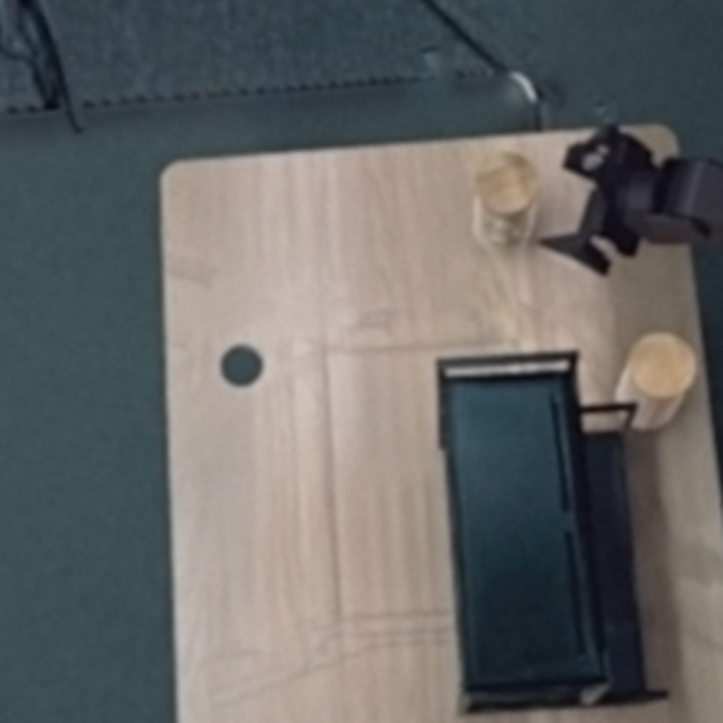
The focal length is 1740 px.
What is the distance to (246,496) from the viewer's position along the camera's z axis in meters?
1.917

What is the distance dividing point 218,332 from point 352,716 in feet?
1.476

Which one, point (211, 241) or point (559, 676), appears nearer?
point (559, 676)

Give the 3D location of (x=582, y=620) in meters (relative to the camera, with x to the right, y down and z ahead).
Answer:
(0.196, 0.230, 1.555)

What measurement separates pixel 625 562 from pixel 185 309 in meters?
0.564

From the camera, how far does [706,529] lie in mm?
1884

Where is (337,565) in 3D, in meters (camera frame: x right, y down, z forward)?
(-0.026, 0.221, 1.893)

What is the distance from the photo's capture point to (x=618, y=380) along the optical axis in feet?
6.328

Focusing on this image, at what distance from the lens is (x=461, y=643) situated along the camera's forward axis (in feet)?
5.074

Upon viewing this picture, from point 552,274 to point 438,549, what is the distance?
337 millimetres

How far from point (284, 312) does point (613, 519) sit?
0.432 metres

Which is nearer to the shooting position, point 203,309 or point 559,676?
point 559,676

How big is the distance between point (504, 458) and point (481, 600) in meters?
0.130

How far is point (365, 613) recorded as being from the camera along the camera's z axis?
6.166 ft

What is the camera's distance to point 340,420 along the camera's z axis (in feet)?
6.341

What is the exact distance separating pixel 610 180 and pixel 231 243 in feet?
1.583

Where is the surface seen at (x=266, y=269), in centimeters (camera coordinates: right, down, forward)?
(-10.8, -10.5, 198.1)

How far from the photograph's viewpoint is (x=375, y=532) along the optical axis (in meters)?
1.900

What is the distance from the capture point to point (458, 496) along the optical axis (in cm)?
158.8

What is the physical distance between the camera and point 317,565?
6.215ft
